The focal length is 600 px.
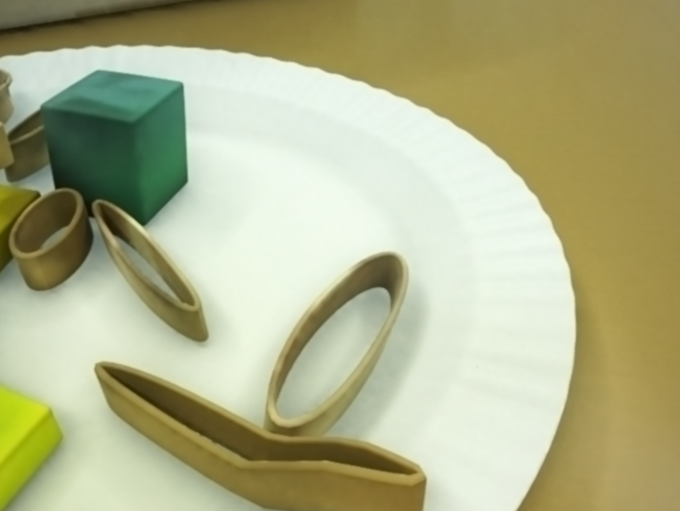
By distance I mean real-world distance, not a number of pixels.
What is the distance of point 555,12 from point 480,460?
0.305m

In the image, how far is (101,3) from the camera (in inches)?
11.72

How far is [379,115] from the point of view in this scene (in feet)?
0.678

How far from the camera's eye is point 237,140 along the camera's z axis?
8.46 inches

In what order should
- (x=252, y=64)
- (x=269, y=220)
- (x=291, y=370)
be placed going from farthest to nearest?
(x=252, y=64) > (x=269, y=220) > (x=291, y=370)

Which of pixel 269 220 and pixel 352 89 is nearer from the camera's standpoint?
pixel 269 220

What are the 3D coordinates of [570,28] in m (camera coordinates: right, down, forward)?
(0.123, -0.122, 0.319)

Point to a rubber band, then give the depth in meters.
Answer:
[47, 277], 0.151 meters

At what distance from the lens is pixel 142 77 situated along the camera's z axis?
0.570 feet

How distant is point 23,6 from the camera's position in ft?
0.919

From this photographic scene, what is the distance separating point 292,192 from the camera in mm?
192

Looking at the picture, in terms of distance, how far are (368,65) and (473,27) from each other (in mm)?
79

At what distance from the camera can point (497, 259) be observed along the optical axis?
0.151 m

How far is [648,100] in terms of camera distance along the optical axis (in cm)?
25.7

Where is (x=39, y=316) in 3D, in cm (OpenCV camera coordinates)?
(-7.4, 1.5, 14.9)

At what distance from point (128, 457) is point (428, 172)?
0.374ft

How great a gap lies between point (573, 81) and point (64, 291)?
22.7 centimetres

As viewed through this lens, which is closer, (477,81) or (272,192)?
(272,192)
